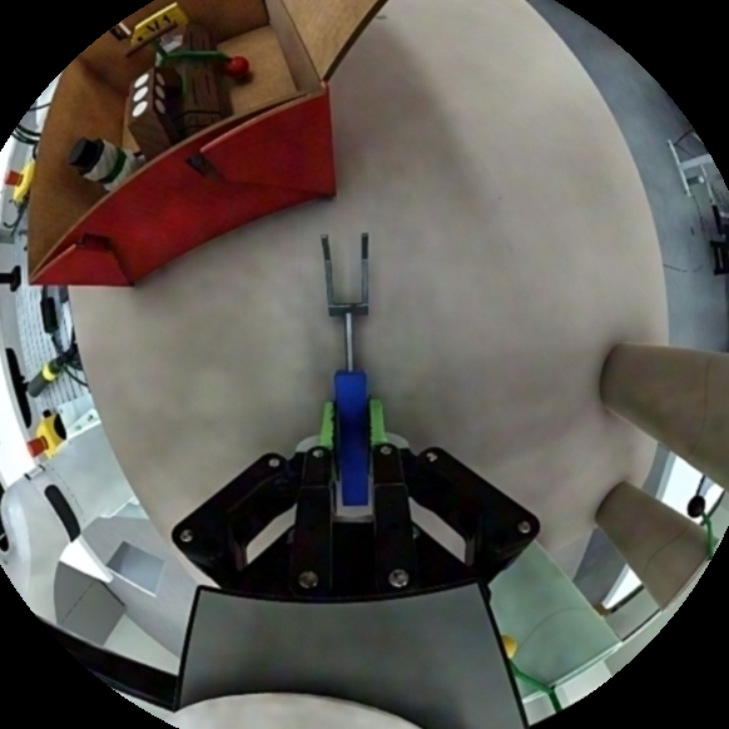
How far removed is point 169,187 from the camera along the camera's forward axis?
80mm

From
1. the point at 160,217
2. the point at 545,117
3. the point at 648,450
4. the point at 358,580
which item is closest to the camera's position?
the point at 358,580

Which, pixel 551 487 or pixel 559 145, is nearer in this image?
pixel 559 145

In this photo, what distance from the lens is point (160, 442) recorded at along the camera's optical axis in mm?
186

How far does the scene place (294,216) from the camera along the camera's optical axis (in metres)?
0.158

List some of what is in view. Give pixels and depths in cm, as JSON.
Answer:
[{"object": "handheld enabling switch", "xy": [44, 378], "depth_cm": 28.6}, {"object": "tan cup", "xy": [650, 390], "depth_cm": 12.6}, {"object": "brown toy", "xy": [155, 117], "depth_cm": 6.6}, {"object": "red cherries", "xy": [239, 68], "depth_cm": 10.8}, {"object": "blue-handled utensil", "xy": [351, 427], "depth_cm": 15.4}]

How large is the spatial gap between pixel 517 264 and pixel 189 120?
22.8 centimetres

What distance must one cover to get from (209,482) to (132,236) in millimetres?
189

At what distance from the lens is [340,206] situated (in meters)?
0.157

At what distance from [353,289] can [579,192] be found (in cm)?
21.0

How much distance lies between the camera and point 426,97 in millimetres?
140

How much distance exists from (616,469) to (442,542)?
0.216 meters

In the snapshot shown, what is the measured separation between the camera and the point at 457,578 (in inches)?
2.57

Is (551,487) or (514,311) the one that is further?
(551,487)

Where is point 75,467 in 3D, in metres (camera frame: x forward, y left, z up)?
(0.217, 0.385, -0.144)

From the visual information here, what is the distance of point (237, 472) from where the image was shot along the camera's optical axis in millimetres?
192

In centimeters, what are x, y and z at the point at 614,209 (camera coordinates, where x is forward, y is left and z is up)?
(15.8, -23.1, 13.8)

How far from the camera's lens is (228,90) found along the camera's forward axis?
12.8 centimetres
